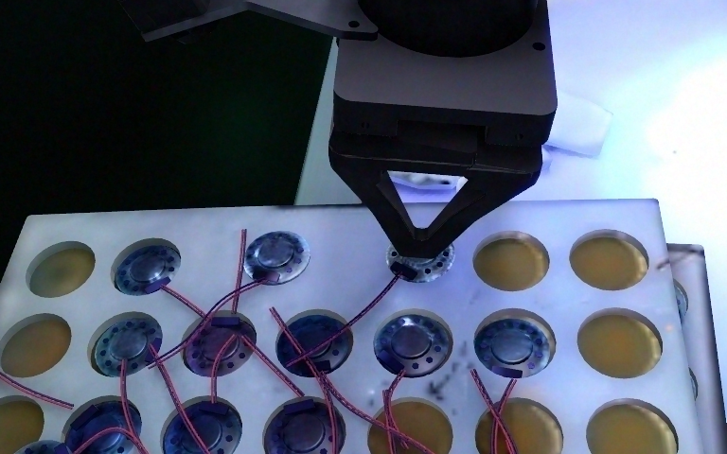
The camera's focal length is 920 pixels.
[request] Let me know how far beyond the round speaker at (x=324, y=362) pixel (x=681, y=192) sits along the viewing direction.
(A) 11.0 inches
(B) 6.7 inches
(C) 18.1 inches
[reply] (B)
[request] How far is it from pixel (x=433, y=393) over to the round speaker at (x=324, y=362)?
(A) 0.9 inches
(B) 1.8 inches
(C) 7.5 inches
(D) 3.7 inches
[reply] (B)
[request] Less than 28 inches from the camera: is that where pixel (x=438, y=321) is?
(A) No
(B) Yes
[reply] (B)
[request] Which is closer: pixel (x=190, y=333), pixel (x=393, y=191)?
(A) pixel (x=190, y=333)
(B) pixel (x=393, y=191)
[reply] (B)
